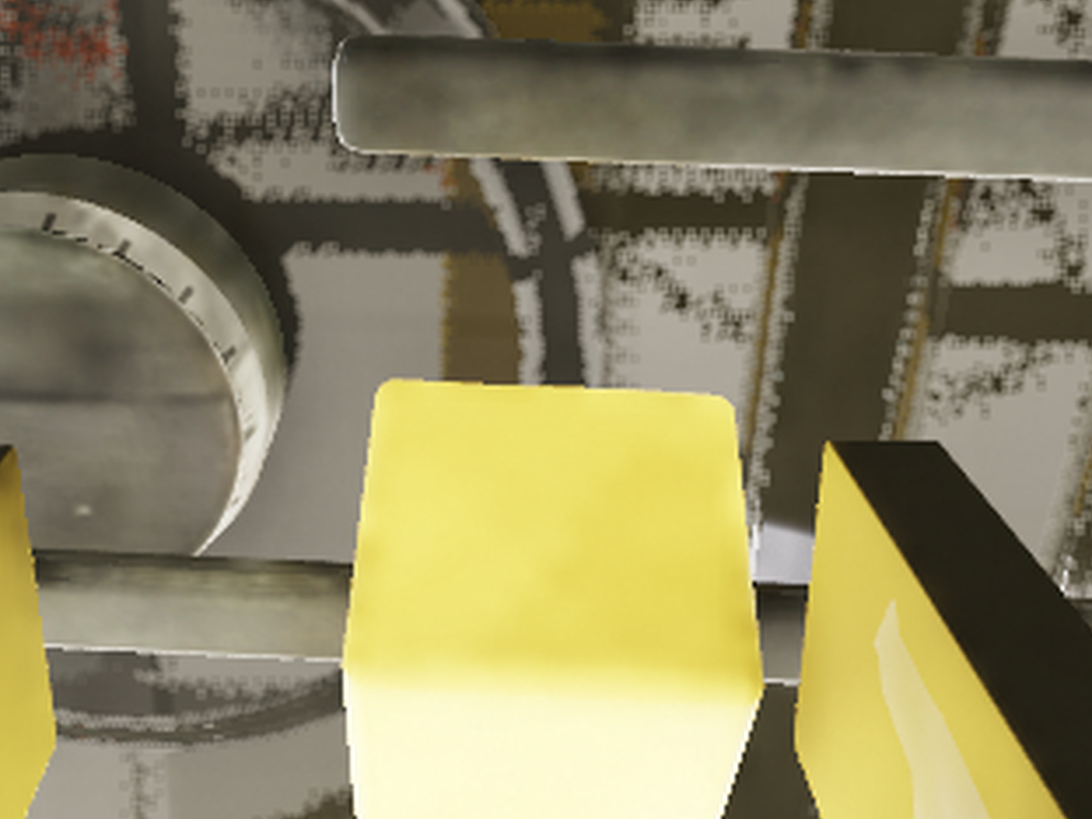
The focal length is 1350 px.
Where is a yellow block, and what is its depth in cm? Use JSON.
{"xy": [565, 579], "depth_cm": 8.9}
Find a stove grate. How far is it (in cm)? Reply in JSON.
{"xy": [1041, 131], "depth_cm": 10.4}
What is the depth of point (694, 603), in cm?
8.8
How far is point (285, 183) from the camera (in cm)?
17.0
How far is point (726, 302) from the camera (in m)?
0.181
